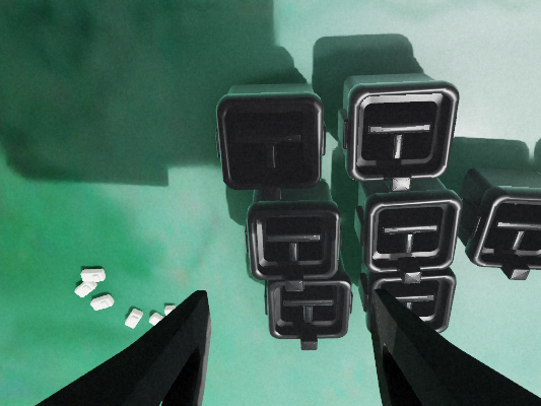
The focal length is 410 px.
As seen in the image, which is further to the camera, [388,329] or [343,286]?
[343,286]

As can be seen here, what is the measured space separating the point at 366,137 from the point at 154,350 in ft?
0.300

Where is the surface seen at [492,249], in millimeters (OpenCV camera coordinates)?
(76, 16, 138)

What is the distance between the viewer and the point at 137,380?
66 mm

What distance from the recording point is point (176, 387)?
0.320 ft

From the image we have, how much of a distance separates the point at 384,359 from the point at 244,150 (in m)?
0.076

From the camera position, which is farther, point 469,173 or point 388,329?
point 469,173

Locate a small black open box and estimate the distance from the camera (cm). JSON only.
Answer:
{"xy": [284, 155], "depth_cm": 13.3}

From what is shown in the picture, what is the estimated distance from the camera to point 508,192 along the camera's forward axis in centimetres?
12.4

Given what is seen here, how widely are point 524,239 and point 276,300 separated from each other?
92 millimetres

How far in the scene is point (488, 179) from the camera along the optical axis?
0.135 m

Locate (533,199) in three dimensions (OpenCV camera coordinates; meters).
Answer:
(0.081, -0.001, 0.124)

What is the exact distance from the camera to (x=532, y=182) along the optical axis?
13.5cm

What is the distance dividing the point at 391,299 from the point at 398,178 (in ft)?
0.120

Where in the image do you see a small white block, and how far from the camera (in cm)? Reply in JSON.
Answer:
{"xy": [85, 274], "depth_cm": 16.7}

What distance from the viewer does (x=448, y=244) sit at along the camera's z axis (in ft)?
0.438

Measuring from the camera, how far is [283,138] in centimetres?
11.9

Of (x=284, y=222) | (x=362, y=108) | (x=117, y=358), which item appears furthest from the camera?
(x=284, y=222)

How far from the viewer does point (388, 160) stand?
0.123 meters
